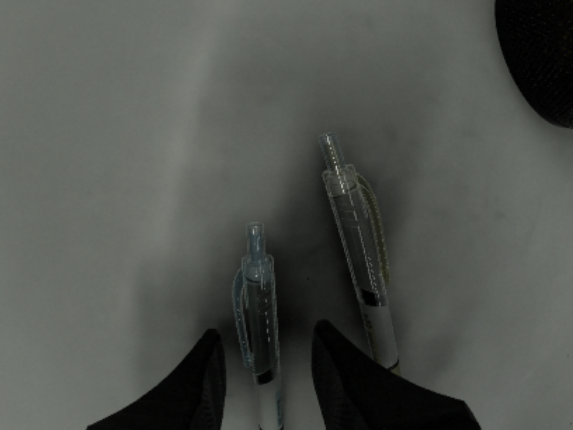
| forward reach from the gripper tips to point (31, 359) | 13 millimetres. |
| gripper advance to level with point (561, 316) | 15 millimetres. |
| point (417, 217) gripper-relative location | Right 57 millimetres / up 46 millimetres / forward 14 millimetres. |
| jaw alignment to point (31, 359) | Left 121 millimetres / down 23 millimetres. |
| point (561, 316) offset left or right of the fingertips | Right 171 millimetres. |
